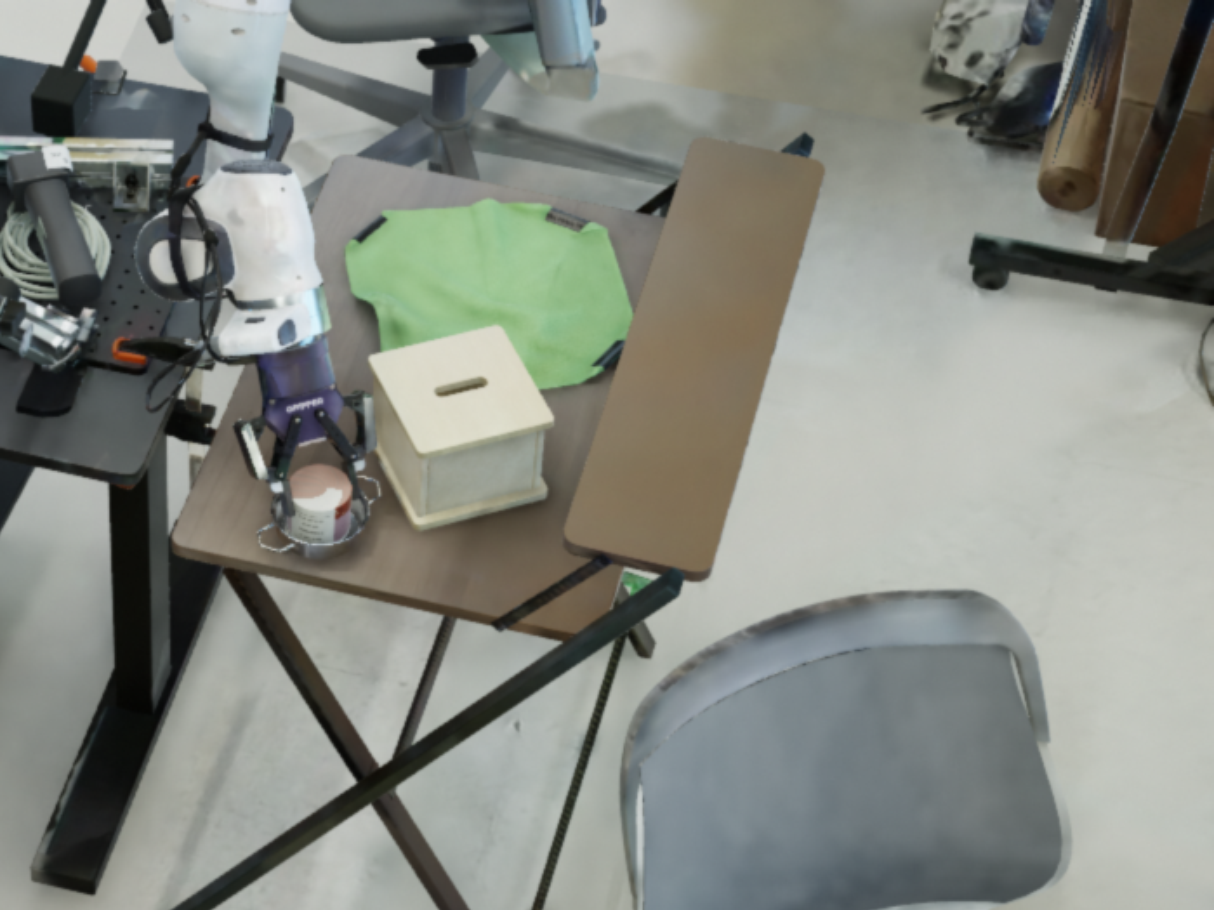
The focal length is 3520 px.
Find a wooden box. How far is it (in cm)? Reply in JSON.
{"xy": [442, 410], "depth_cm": 353.0}
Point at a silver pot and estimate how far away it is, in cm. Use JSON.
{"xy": [315, 551], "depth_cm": 352.5}
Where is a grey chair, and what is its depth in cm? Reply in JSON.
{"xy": [829, 758], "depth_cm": 328.4}
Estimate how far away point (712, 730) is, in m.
3.202
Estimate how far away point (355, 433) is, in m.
3.662
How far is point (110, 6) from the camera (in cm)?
527.5
